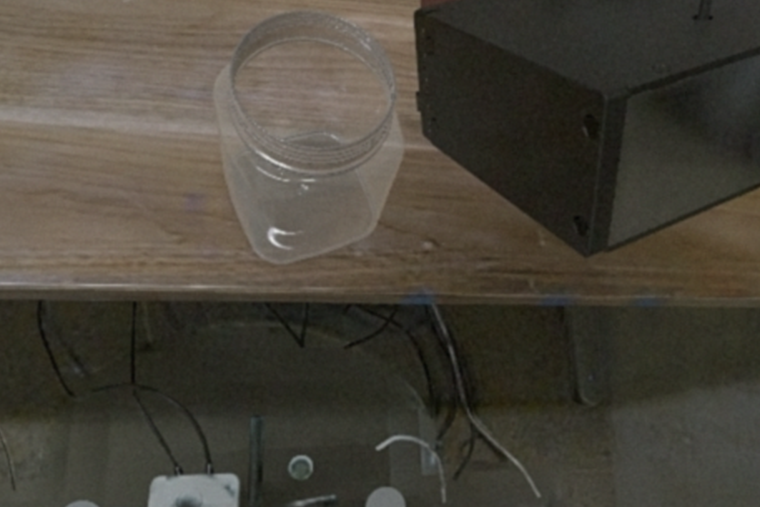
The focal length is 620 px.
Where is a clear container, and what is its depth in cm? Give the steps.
Pixel: (270, 102)
Endpoints: (294, 11), (327, 252)
Apparent span = √((327 − 294)² + (252 − 11)²) = 243 px
Actual span ≈ 14.1 cm
Distance from the camera = focal length × actual span ÷ apparent span = 620 × 14.1 ÷ 243 = 36.0 cm
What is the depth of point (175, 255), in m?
0.39
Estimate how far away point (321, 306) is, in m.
1.29
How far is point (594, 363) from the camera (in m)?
1.34
